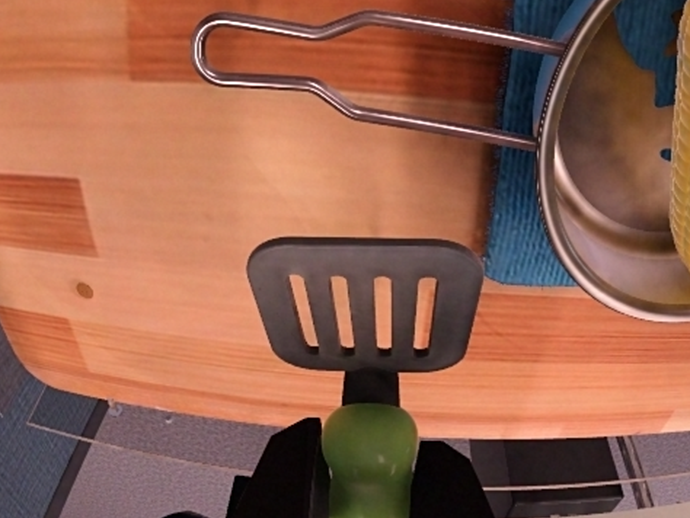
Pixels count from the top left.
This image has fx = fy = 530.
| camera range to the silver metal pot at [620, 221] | 13.2 centimeters |
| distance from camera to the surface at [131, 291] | 17.2 centimeters |
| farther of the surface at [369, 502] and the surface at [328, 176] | the surface at [328, 176] |
